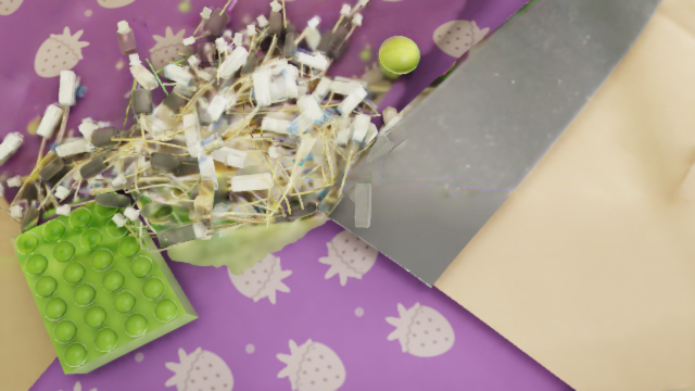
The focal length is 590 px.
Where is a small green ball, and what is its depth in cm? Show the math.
Position in the image: (396, 49)
Edge pixels: (379, 54), (420, 54)
Size in pixels = 420 − 379 = 41 px
True size ≈ 3.1 cm
Depth = focal length × true size / size in pixels = 590 × 3.1 / 41 = 44.6 cm
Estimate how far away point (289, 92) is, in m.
0.43
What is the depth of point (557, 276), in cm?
41.1
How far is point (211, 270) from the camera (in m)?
0.43
